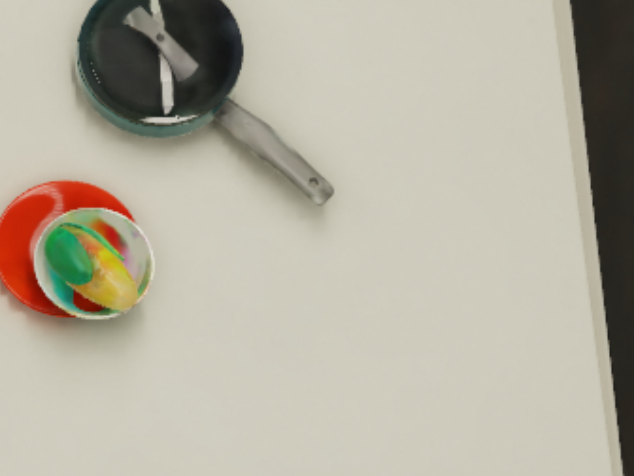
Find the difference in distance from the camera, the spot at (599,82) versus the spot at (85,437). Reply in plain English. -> The spot at (599,82) is 0.9 m farther back.
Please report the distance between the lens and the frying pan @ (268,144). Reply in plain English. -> I'd estimate 3.1 m.
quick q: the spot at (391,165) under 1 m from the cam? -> No.
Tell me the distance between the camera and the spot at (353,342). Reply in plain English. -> I'd say 3.1 m.
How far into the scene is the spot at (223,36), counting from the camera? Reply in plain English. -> Looks like 3.1 m.
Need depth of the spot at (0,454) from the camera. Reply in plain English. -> I'd estimate 3.0 m.
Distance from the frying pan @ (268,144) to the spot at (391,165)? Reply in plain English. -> 0.1 m
